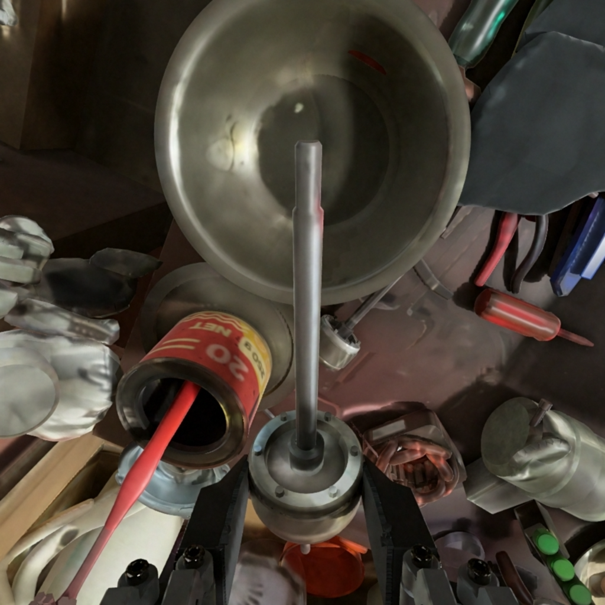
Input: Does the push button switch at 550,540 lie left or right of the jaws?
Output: Compared with the jaws, the push button switch at 550,540 is off to the right.
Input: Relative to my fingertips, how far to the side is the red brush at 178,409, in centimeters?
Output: The lateral offset of the red brush at 178,409 from the gripper fingertips is 8.5 cm to the left.
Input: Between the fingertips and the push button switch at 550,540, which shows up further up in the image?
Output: The fingertips are further up in the image.
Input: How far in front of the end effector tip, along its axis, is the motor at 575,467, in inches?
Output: For the fingertips to be even with the motor at 575,467, the arm must advance 4.5 in.
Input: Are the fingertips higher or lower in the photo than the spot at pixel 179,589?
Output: In the photo, the fingertips appear higher than the spot at pixel 179,589.
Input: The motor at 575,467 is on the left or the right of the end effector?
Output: From the hand's current position, the motor at 575,467 is to the right.
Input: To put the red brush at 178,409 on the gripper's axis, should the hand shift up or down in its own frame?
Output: For pointing at the red brush at 178,409, the required vertical shift in the gripper's frame is down.
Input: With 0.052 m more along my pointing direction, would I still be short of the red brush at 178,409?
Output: Yes
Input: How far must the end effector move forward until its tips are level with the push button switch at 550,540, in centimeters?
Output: Projected onto the approach axis, the distance from the fingertips to the push button switch at 550,540 comes to 14.6 cm.
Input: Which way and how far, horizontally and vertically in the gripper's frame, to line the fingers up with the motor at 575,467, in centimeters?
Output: The alignment correction needed for the motor at 575,467 in gripper coordinates is 20.5 cm to the right and 7.6 cm down.
